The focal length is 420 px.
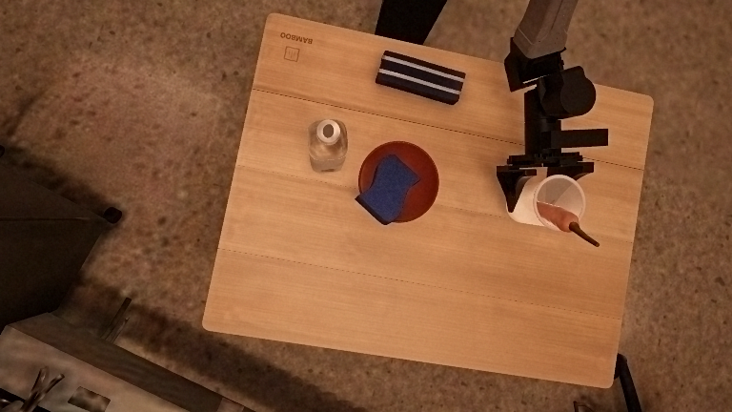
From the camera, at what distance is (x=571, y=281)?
2.696 feet

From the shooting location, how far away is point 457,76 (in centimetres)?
78.6

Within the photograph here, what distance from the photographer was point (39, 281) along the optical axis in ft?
3.082

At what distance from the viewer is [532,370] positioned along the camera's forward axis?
31.67 inches

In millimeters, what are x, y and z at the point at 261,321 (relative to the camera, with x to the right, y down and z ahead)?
(-189, 210, 756)

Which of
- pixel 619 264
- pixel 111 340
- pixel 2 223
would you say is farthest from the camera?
pixel 111 340

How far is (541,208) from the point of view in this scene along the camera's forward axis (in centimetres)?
69.6

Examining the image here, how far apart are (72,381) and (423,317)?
64.6cm

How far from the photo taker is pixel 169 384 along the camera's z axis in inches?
32.34

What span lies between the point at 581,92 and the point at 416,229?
0.356 meters

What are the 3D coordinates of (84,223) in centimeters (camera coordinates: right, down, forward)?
(-68.5, 4.3, 101.3)

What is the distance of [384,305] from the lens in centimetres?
78.1

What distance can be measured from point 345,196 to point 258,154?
0.584 ft

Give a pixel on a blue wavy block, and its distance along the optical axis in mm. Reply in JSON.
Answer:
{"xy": [387, 179], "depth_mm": 726}

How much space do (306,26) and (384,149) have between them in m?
0.287

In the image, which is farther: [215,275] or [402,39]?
[402,39]

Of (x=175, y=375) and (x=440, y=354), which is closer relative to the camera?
(x=440, y=354)

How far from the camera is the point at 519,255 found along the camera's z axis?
2.668ft

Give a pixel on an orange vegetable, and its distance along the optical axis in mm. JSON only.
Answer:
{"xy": [554, 216], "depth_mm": 661}
